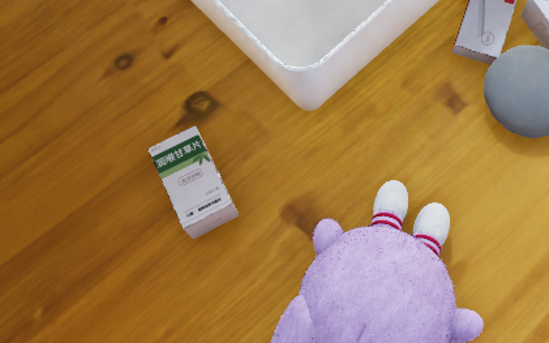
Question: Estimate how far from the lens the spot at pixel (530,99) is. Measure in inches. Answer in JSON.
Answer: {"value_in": 19.2}

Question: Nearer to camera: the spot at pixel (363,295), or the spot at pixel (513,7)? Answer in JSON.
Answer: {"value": "spot at pixel (363,295)"}

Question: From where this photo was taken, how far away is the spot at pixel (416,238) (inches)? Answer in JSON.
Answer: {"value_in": 18.4}

